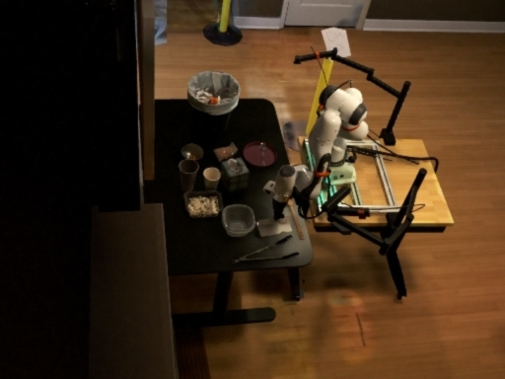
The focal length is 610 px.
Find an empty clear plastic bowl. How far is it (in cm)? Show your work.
Location: (240, 215)
Edges: (222, 220), (255, 220)
Apparent size = 255 − 222 = 33 px
True size ≈ 16.6 cm
Distance from the camera = focal length × true size / apparent size = 610 × 16.6 / 33 = 306.8 cm
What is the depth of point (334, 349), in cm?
344.1
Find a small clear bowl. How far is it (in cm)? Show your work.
Location: (193, 149)
Edges: (181, 152), (202, 152)
Apparent size = 202 − 181 = 21 px
True size ≈ 11.5 cm
Distance from the camera = focal length × true size / apparent size = 610 × 11.5 / 21 = 334.0 cm
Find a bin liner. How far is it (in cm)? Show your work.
Location: (224, 81)
Edges: (187, 93), (239, 93)
Apparent size = 239 − 187 = 52 px
True size ≈ 27.8 cm
Distance from the camera = focal length × true size / apparent size = 610 × 27.8 / 52 = 326.1 cm
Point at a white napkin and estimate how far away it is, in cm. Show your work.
Location: (276, 225)
Edges: (258, 228), (288, 223)
Apparent size = √((288 − 258)² + (228 − 223)²) = 30 px
True size ≈ 16.1 cm
Distance from the camera = focal length × true size / apparent size = 610 × 16.1 / 30 = 327.4 cm
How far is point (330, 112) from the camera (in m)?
2.582
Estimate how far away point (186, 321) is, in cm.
340.8
